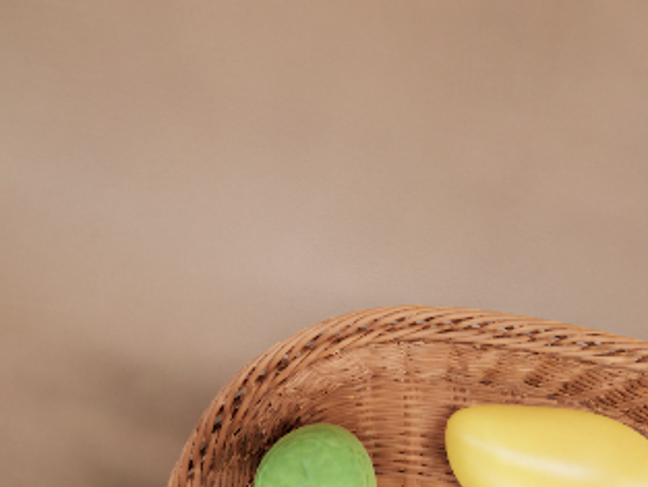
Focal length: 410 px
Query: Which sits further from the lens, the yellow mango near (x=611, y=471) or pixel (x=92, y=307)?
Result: That's pixel (x=92, y=307).
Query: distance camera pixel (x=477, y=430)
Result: About 192 millimeters.
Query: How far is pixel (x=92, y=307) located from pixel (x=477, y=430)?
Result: Straight line: 250 millimeters.
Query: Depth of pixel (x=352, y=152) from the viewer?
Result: Its depth is about 298 millimeters.
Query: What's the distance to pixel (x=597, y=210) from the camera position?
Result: The depth is 277 millimeters.
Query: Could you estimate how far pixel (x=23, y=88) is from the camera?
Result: Depth: 324 millimeters.
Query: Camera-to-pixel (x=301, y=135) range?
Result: 304 millimeters or so.
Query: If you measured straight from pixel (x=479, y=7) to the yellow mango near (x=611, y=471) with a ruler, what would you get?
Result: My estimate is 306 millimeters.
